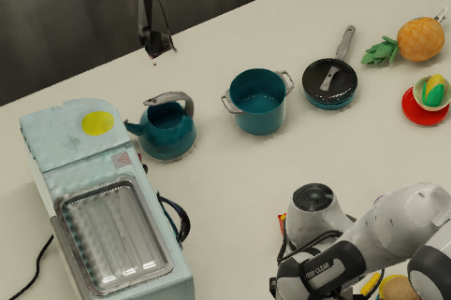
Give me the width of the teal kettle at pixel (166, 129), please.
Approximately 0.14 metres.

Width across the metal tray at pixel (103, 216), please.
Approximately 0.16 metres.

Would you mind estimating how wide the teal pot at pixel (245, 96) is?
Approximately 0.12 metres.

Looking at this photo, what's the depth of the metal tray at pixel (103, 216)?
Approximately 3.28 metres.

